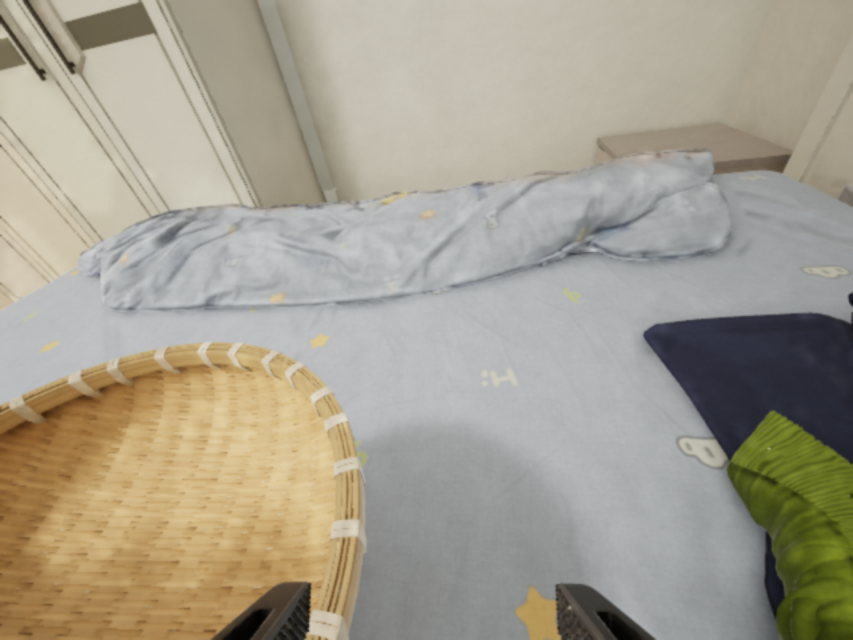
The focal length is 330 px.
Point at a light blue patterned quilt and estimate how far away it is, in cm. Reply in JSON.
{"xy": [395, 251], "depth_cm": 67.9}
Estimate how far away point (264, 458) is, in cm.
24.5
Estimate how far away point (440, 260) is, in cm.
64.8
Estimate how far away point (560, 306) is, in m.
0.551
